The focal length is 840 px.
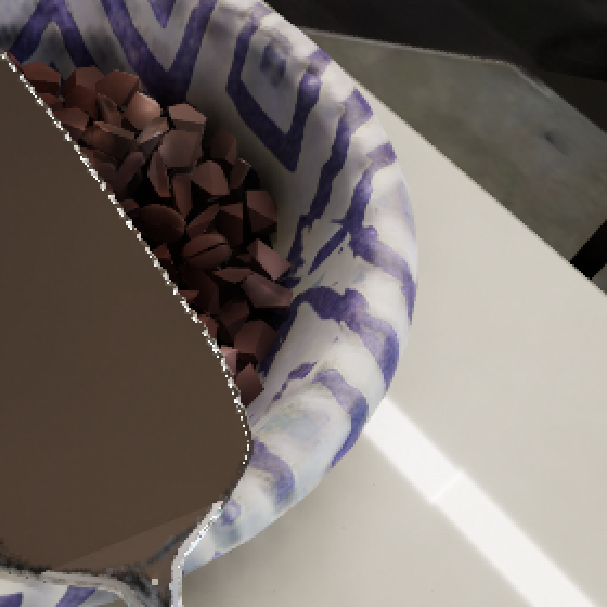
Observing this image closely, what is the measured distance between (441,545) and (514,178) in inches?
53.79

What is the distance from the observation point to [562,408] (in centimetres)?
19.2

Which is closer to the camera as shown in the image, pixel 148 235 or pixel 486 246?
pixel 148 235

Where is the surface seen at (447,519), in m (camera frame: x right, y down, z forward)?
(0.029, 0.044, 0.172)

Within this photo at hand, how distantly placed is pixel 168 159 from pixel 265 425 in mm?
71

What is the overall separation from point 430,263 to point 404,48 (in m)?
1.466

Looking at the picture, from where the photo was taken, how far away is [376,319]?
14.8 cm

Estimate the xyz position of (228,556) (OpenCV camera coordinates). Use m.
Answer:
(-0.014, 0.048, 0.157)

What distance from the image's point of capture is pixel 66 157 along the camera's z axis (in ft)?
0.462

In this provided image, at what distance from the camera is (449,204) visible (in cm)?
21.8

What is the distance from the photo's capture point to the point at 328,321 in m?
0.153

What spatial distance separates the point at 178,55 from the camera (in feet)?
0.627

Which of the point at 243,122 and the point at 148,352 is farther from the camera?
the point at 243,122

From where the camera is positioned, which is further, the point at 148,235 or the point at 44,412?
the point at 148,235

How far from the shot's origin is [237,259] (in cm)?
18.2

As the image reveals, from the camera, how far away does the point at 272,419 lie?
0.136m

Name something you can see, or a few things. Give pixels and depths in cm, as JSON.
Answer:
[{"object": "serving utensil", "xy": [31, 259], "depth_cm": 13.1}, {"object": "coffee bean", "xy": [209, 252], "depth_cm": 17.4}]

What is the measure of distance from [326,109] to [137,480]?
0.296ft
